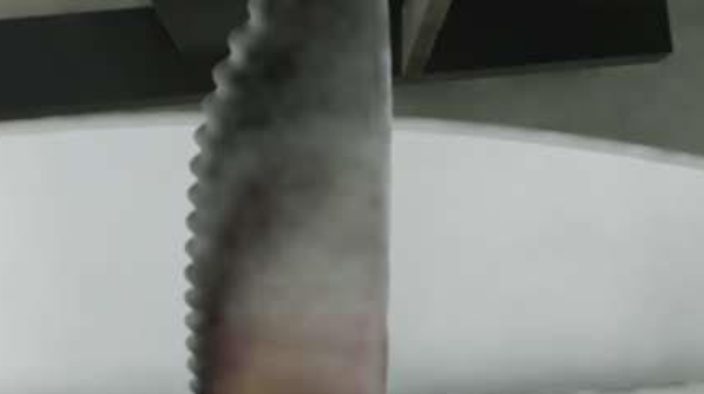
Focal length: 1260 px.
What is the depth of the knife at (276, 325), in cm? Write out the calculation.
Real size ≈ 1.7 cm
Endpoints: (185, 324), (389, 328)
Size in pixels = sqrt((389 - 185)^2 + (328 - 324)^2) = 204 px
Distance = focal length * real size / size in pixels = 1260 * 1.7 / 204 = 10.5 cm
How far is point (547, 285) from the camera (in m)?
0.237
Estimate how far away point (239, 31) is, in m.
0.081
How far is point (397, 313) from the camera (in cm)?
23.7
